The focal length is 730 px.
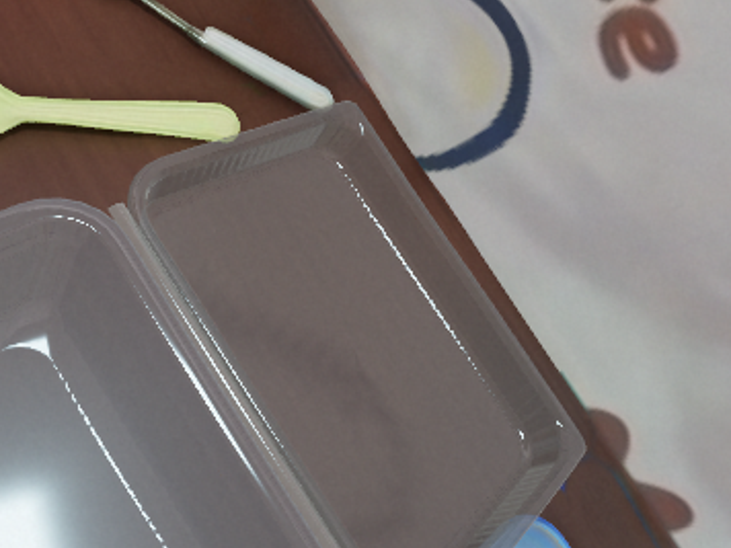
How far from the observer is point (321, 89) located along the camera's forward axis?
417 millimetres

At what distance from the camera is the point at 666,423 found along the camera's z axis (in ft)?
1.368

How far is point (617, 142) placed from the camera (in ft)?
0.993

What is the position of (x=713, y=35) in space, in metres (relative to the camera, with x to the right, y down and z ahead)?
(0.121, -0.083, 0.246)

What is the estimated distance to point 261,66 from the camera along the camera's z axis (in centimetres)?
40.1

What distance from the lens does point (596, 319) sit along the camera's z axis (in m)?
0.407

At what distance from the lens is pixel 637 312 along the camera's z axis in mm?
386

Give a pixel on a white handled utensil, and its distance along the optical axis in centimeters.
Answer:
(290,85), 40.6 centimeters

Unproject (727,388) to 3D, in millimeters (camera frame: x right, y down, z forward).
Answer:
(192, 60, 387)

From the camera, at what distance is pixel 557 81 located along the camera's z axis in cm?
30.2

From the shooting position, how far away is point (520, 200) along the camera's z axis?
38.0 centimetres
